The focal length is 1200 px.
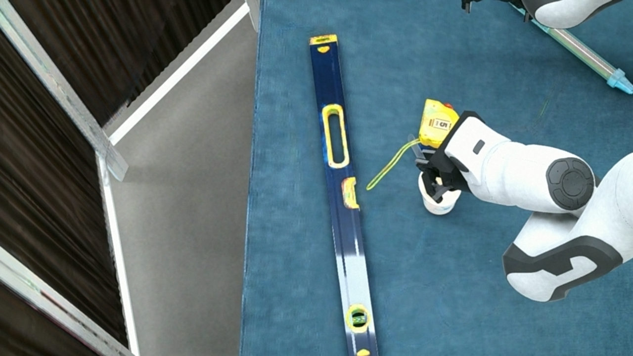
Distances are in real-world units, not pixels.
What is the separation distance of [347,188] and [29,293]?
537 millimetres

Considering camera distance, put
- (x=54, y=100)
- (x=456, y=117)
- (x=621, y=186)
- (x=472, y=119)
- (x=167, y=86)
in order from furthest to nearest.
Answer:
1. (x=167, y=86)
2. (x=54, y=100)
3. (x=456, y=117)
4. (x=472, y=119)
5. (x=621, y=186)

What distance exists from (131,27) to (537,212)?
1.123 m

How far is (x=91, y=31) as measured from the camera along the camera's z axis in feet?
7.667

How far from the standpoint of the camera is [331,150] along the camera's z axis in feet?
6.658

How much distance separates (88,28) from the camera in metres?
2.321

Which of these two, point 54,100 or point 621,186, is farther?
point 54,100

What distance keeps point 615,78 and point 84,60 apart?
103.8 cm

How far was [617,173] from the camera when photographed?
54.92 inches

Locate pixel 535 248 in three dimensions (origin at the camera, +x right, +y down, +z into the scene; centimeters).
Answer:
(28.9, 9.3, 158.8)

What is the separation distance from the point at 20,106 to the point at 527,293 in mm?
955

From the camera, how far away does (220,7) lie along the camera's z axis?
270.5 centimetres

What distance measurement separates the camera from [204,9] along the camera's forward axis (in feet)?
8.700

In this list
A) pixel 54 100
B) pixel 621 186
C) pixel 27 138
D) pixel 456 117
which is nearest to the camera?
pixel 621 186

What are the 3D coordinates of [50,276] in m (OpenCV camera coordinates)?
(-0.442, 0.163, 1.995)

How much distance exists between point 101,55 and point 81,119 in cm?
15.6

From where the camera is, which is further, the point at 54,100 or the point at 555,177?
the point at 54,100

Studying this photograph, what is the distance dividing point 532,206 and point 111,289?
1139 mm

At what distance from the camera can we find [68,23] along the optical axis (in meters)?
2.254

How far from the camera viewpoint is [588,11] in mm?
1570

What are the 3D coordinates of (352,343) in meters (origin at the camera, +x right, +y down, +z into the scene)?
(0.058, 0.262, 1.902)

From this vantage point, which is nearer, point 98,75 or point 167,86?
point 98,75

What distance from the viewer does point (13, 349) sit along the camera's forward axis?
1.773m
